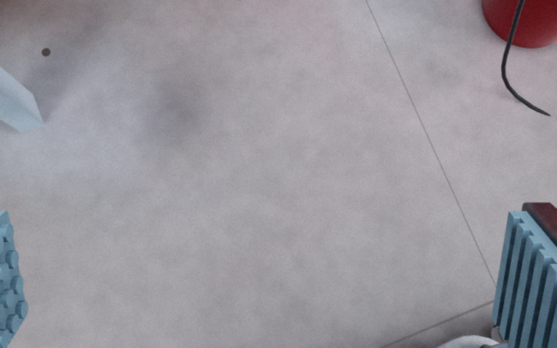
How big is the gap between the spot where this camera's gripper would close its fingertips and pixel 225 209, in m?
0.91

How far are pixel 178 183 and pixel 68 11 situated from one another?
1.210 feet

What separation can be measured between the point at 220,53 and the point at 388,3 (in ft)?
1.03

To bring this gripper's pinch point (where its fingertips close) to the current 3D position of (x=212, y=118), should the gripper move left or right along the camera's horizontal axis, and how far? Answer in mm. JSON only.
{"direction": "left", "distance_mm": 109}

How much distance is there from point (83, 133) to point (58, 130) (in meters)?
0.04

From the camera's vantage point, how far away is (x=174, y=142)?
104.4cm

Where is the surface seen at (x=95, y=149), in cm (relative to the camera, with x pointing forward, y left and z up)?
(104.0, 31.0, 4.1)

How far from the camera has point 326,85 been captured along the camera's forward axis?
1.07 meters

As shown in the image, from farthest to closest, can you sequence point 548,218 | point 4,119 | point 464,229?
1. point 464,229
2. point 4,119
3. point 548,218

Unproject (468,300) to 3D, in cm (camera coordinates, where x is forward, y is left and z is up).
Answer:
(100.0, -30.9, -20.6)

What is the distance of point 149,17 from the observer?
3.563 ft

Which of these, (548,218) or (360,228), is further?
(360,228)

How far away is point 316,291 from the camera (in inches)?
39.36

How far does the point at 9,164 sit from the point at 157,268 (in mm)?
309

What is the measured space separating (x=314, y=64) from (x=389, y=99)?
0.472ft

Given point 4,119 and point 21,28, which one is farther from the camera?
point 21,28

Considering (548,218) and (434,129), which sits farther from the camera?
(434,129)

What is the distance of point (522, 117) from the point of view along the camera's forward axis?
1.06m

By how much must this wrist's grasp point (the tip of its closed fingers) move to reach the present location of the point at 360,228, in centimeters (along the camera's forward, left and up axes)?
(89.8, -14.0, -7.9)

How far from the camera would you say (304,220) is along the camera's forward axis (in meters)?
1.02

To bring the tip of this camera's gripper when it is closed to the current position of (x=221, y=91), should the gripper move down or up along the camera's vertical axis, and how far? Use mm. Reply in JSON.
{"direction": "up", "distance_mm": 153}

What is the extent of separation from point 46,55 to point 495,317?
108.2cm

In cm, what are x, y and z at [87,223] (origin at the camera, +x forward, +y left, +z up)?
(101.6, 31.7, -8.2)

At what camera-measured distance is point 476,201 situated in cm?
103.1

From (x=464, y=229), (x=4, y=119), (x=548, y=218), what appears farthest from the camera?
(x=464, y=229)

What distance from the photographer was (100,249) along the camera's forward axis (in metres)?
1.01

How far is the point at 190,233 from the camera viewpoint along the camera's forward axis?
39.96 inches
